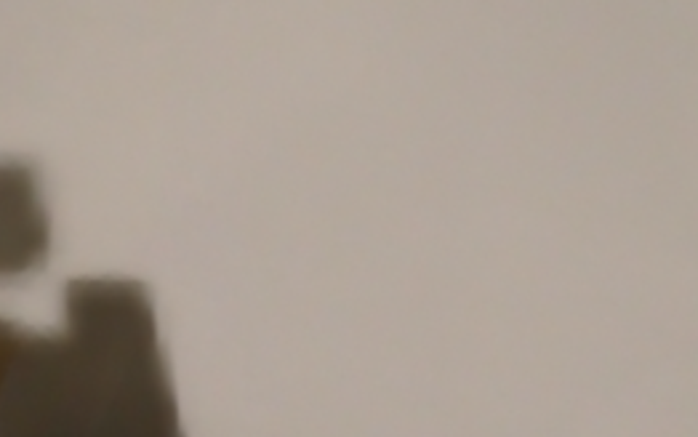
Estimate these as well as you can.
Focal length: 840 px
depth at the surface at (177, 281): 23.3cm
distance camera to the surface at (360, 163): 25.6cm
the surface at (688, 377) camera range: 24.4cm
the surface at (403, 17) observed depth: 28.0cm
farther from viewpoint the surface at (217, 281) vs the surface at (518, 97): the surface at (518, 97)
depth to the surface at (179, 374): 22.3cm
Euclidean distance the surface at (360, 163) to the surface at (217, 281): 5.7cm
